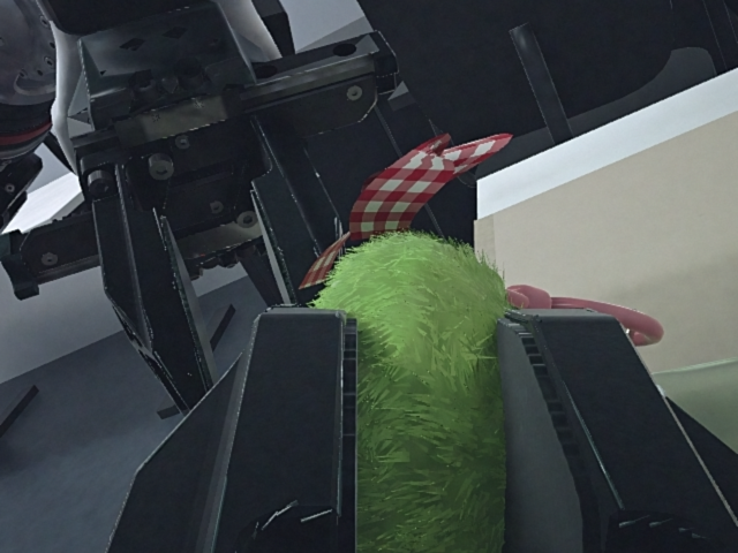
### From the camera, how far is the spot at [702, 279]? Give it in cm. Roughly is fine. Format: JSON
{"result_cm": 47}

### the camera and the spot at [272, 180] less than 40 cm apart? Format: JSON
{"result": true}

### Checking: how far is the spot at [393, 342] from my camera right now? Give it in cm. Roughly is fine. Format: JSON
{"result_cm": 8}

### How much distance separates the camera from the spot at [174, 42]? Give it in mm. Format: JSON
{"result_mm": 191}

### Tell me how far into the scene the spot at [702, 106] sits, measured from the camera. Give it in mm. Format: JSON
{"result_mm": 683}

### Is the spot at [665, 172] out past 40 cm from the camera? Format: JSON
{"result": true}

